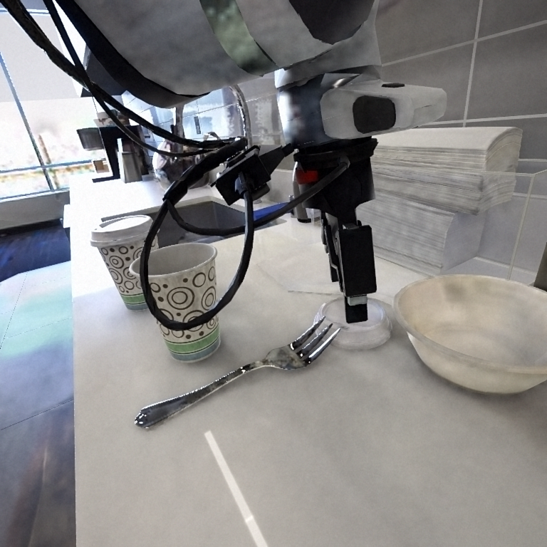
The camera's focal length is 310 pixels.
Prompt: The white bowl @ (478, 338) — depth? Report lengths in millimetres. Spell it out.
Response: Three hundred thirty-two millimetres

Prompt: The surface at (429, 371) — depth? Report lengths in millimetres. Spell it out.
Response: Three hundred one millimetres

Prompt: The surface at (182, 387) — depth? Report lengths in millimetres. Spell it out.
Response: Three hundred fifteen millimetres

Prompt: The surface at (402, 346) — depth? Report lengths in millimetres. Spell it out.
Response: Three hundred thirty-six millimetres

